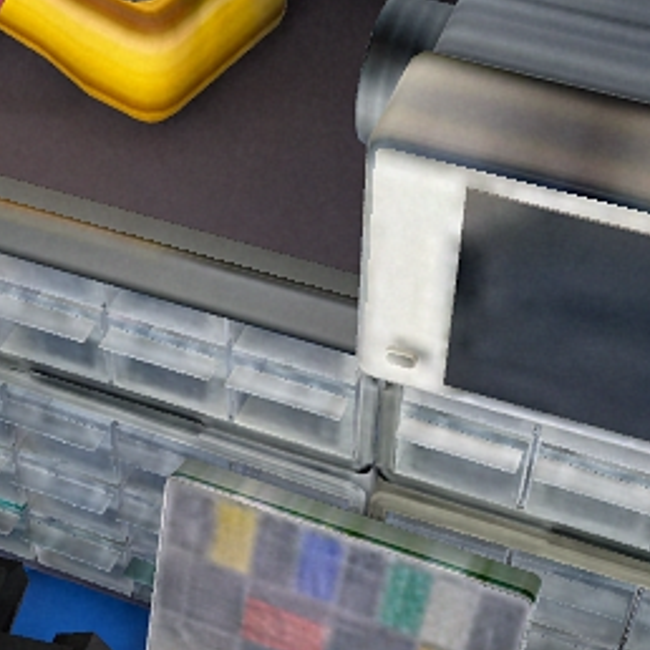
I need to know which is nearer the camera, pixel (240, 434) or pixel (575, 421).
pixel (575, 421)
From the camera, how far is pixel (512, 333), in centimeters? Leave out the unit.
38.6
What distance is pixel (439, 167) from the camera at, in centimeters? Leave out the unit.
35.6
